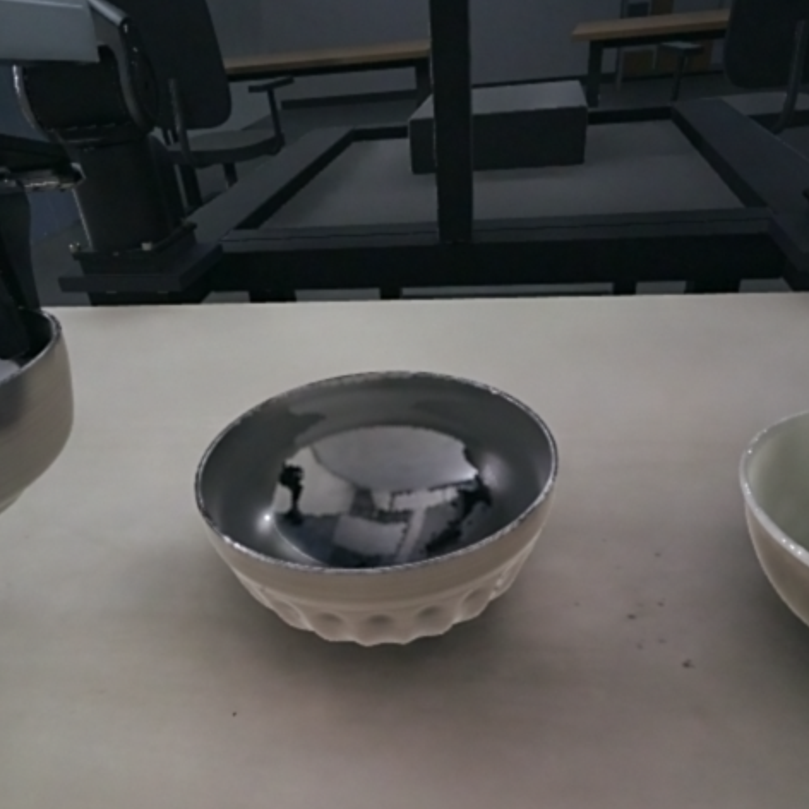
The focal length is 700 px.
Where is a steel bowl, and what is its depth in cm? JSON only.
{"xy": [412, 521], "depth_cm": 31.9}
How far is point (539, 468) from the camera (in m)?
0.271
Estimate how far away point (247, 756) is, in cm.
24.0
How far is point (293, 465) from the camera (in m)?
0.323
